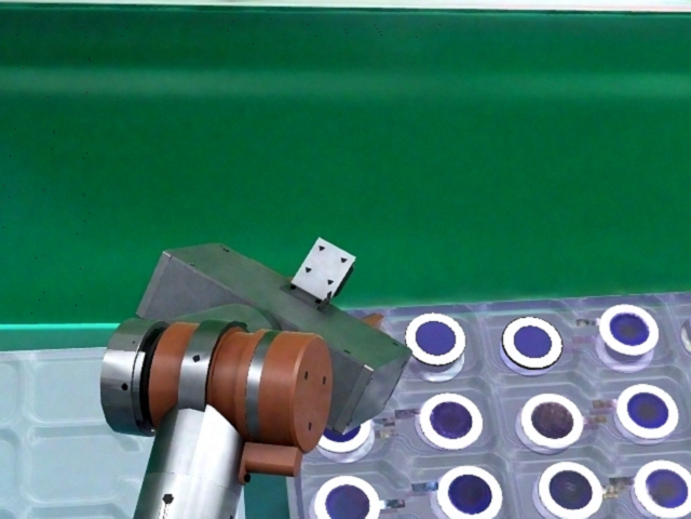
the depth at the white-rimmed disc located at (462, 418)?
983mm
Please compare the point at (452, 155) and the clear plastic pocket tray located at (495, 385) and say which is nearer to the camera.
The clear plastic pocket tray located at (495, 385)
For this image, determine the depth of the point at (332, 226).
1110mm
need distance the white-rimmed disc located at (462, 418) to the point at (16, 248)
352mm
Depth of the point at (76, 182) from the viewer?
1115mm
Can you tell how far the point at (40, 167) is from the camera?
1121mm
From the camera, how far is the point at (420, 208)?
1127mm
